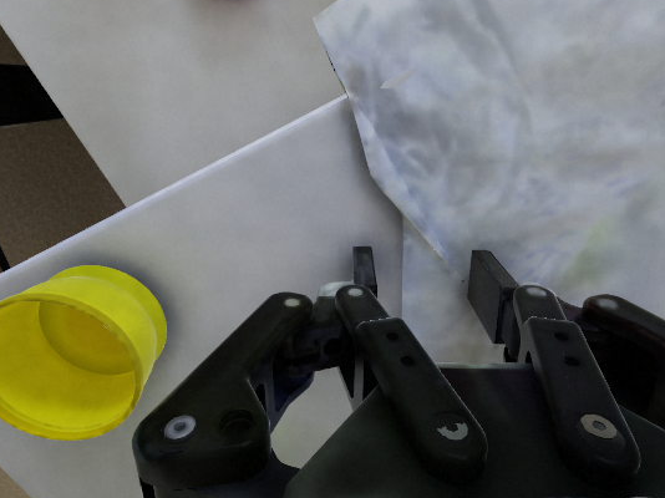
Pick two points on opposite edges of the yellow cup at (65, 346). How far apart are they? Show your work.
Physical span ≈ 5.8 cm
Edges: (36, 285), (107, 432)
Span in the image = √((107 − 36)² + (432 − 285)²) = 163 px
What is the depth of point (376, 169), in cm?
15.3
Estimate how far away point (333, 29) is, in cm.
14.6
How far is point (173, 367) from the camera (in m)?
0.187
